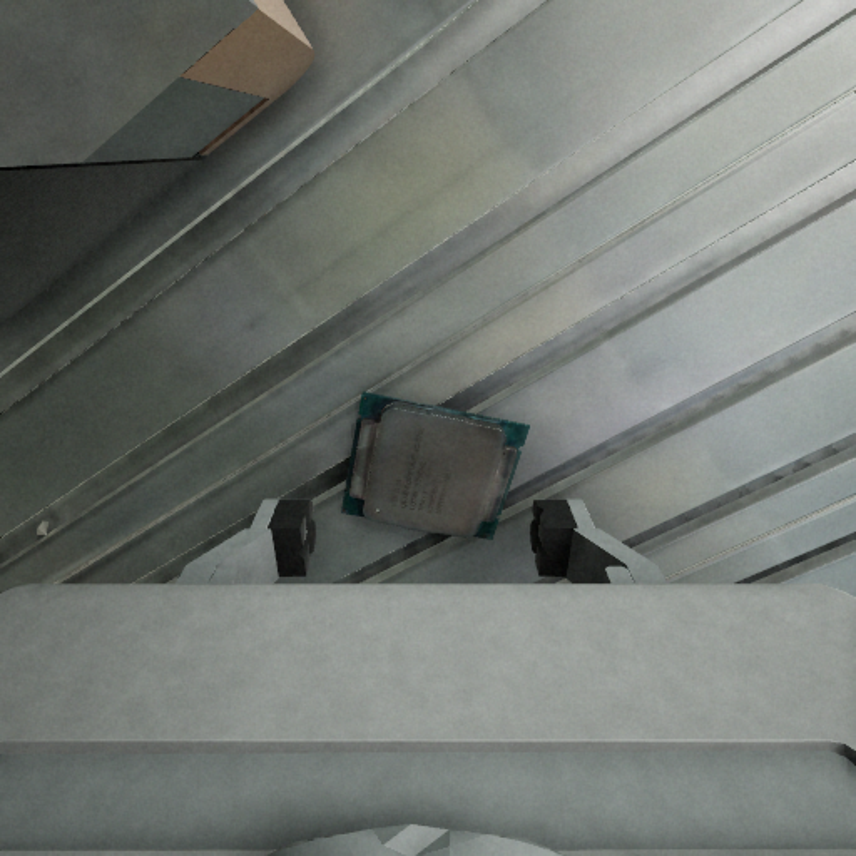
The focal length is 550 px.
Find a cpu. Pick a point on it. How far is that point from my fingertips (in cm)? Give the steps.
Where the fingertips would meet: pixel (423, 514), depth ≈ 17.6 cm
Cpu: pixel (440, 473), depth ≈ 17.4 cm
Ahead = object depth - fingertip depth = 17.4 - 17.6 = -0.2 cm
Right of the fingertips ≈ 0.6 cm
Down from the fingertips ≈ -1.3 cm
Total distance = √(ahead² + right² + down²) = √((-0.2)² + 0.6² + (-1.3)²) = 1.4 cm
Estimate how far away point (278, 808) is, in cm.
8.4
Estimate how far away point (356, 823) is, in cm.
8.2
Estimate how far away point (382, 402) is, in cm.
16.7
